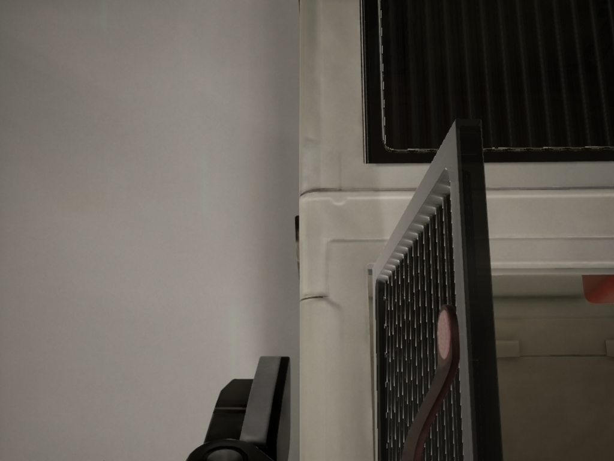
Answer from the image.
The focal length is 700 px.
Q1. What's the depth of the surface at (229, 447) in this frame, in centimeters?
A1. 11.0 centimeters from the camera.

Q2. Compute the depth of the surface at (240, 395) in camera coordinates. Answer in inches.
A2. Roughly 5.4 inches.

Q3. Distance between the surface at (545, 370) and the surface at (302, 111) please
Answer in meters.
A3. roughly 0.377 meters

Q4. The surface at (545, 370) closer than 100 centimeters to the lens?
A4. Yes.

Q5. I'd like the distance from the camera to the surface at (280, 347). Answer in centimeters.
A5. The surface at (280, 347) sits about 68.2 centimeters away.

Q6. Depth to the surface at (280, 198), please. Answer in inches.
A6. Around 28.5 inches.

